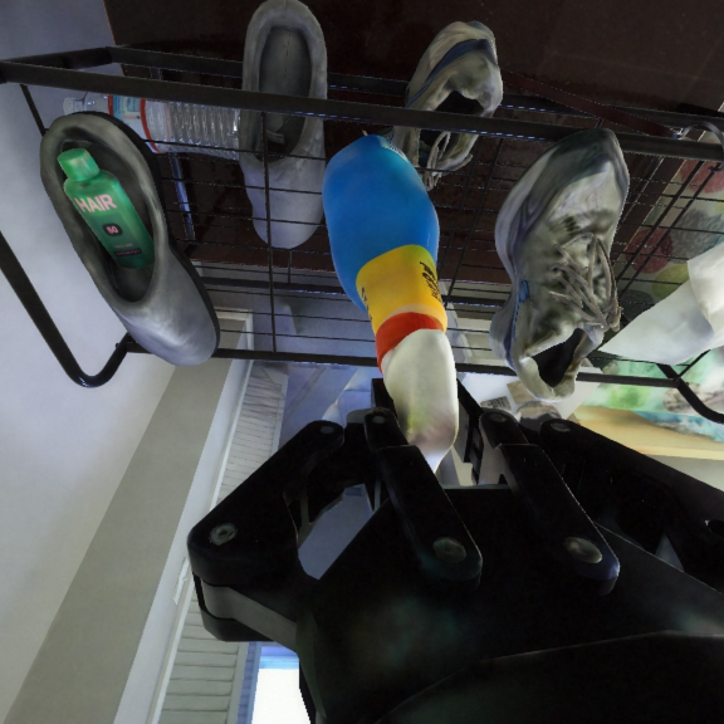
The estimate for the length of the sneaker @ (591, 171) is 0.254 metres.
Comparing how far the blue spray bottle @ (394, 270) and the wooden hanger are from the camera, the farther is the wooden hanger.
